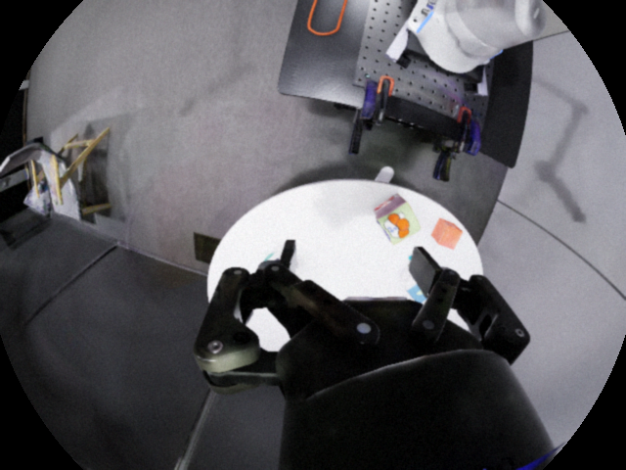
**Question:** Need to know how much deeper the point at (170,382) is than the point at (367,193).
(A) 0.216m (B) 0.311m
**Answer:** B

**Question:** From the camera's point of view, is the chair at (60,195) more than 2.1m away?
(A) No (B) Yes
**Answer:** A

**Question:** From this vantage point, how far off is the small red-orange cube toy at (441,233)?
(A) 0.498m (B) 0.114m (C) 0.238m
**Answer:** A

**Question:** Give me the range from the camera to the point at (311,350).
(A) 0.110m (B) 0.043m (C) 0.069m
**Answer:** C

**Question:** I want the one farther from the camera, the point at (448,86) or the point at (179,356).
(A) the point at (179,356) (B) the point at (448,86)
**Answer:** A

